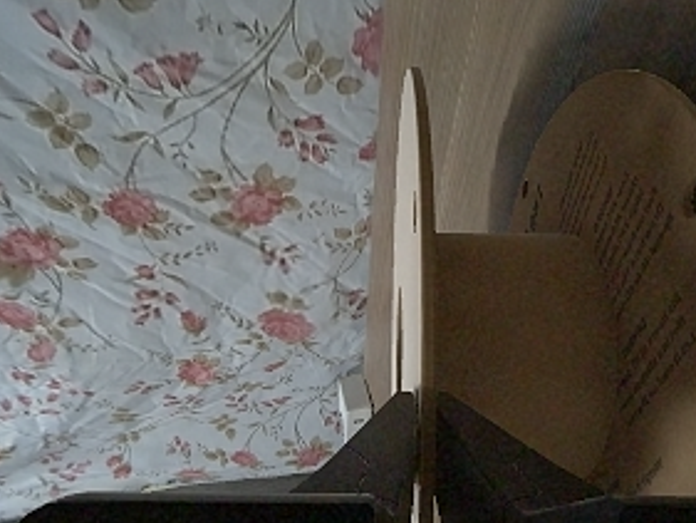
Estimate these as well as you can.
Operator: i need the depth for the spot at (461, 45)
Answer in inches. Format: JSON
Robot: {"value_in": 11.9}
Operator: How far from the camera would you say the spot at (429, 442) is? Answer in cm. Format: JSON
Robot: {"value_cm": 8.2}
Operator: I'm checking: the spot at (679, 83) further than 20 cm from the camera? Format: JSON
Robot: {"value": false}
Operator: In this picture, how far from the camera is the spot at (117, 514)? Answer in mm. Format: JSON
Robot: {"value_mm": 35}
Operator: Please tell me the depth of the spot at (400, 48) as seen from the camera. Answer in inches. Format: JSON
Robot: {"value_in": 16.2}
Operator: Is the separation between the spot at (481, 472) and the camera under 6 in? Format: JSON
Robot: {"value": true}
